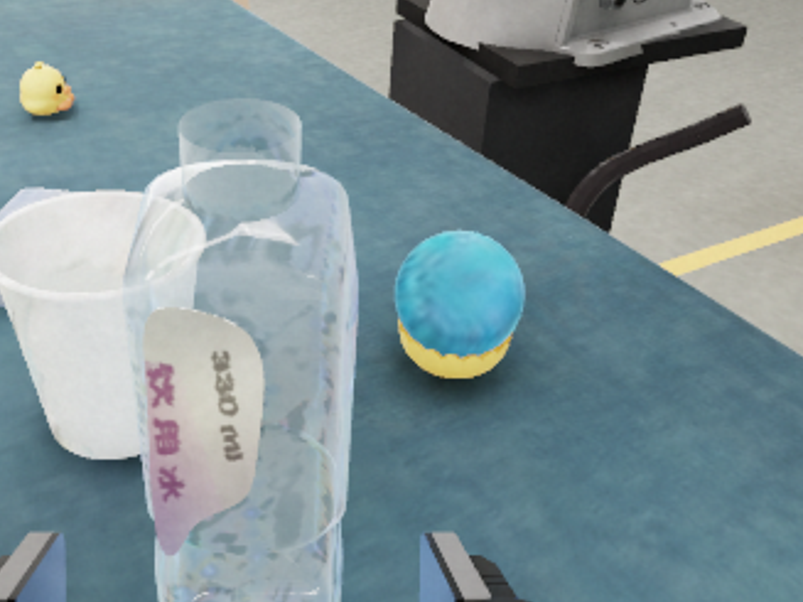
Looking at the image, does the yellow toy eggshell sit to the right of the end effector?
Answer:
yes
Is the clear water bottle at [224, 504] at a distance of less than 30 mm from the tips of the gripper fingers?
Answer:
yes
Distance from the end of the fingers to the point at [369, 586], please. Tell me briefly.
Answer:
Around 111 mm, I'd say.
